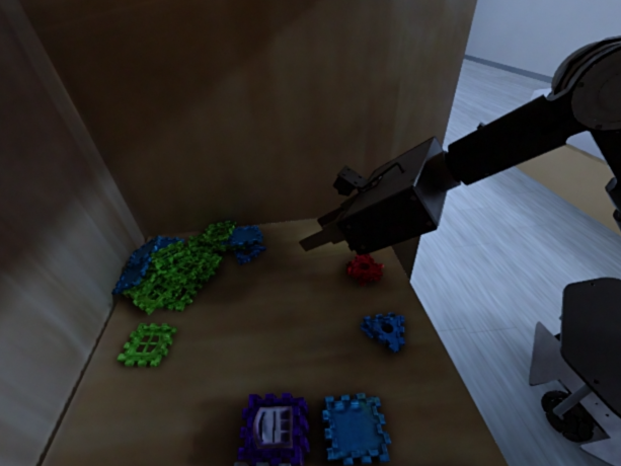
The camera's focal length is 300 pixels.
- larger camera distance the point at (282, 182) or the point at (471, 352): point at (471, 352)
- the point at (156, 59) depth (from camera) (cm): 35.2
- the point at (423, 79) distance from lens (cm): 41.2
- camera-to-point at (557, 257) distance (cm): 155.4
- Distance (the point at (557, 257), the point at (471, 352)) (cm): 81.1
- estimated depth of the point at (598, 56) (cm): 22.0
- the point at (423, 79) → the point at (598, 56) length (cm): 21.4
